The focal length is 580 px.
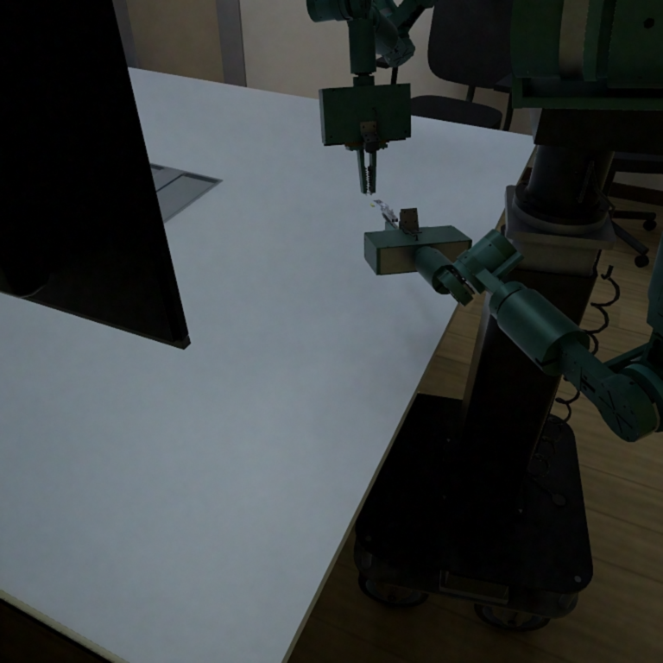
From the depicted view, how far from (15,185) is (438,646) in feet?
4.435

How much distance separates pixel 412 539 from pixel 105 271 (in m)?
0.905

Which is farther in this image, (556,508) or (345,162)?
(345,162)

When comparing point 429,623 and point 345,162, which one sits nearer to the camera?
point 429,623

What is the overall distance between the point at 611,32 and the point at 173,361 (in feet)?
2.884

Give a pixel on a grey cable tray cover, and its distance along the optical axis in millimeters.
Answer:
(161,180), 1603 millimeters

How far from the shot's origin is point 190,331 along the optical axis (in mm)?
1119

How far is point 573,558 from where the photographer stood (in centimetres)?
116.3

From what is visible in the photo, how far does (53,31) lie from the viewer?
14.88 inches

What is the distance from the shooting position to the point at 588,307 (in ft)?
7.854

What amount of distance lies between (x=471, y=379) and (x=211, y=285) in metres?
0.568

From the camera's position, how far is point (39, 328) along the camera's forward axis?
1122 mm

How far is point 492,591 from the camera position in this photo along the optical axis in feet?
3.859

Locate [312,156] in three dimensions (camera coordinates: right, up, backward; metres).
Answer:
(-0.058, 0.520, -1.736)

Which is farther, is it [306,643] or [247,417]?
[306,643]

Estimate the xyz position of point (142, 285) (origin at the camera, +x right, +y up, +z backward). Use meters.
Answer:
(-0.165, 0.040, -0.508)

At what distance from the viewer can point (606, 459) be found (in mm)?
1807

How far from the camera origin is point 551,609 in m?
1.190
